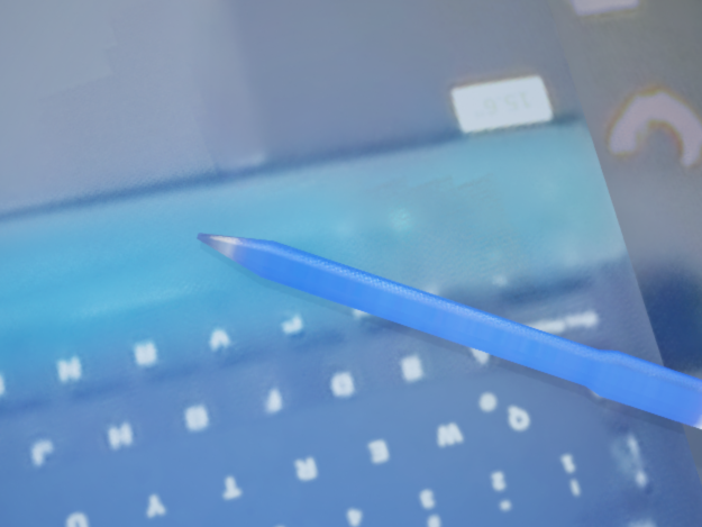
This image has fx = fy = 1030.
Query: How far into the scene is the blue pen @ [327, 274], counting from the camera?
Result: Approx. 24.7 cm
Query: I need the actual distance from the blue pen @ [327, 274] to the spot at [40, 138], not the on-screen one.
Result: Approx. 8.2 cm
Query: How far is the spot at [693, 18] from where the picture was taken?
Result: Approx. 30.8 cm
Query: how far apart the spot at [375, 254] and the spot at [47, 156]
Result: Approx. 8.6 cm
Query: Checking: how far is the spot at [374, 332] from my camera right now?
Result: Approx. 25.4 cm
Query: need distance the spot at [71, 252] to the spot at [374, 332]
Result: Approx. 7.7 cm
